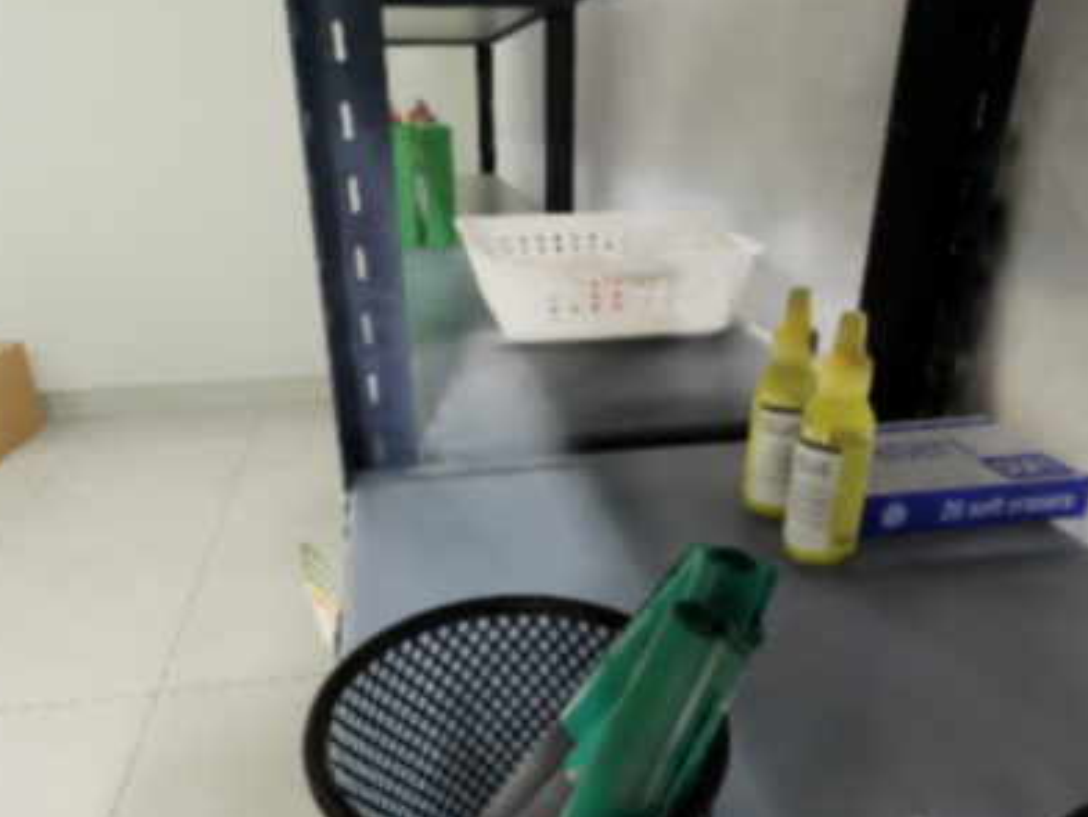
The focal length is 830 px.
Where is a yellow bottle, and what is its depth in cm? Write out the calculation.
Location: (818, 458)
Opposite edges: (812, 564), (852, 343)
Span in pixels = sqrt((852 - 812)^2 + (564 - 343)^2) = 225 px
Physical span ≈ 10.8 cm
Distance = focal length * physical span / span in pixels = 830 * 10.8 / 225 = 39.8 cm
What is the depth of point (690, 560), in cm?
17.4
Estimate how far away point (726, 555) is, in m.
0.14
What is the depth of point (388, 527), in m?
0.46
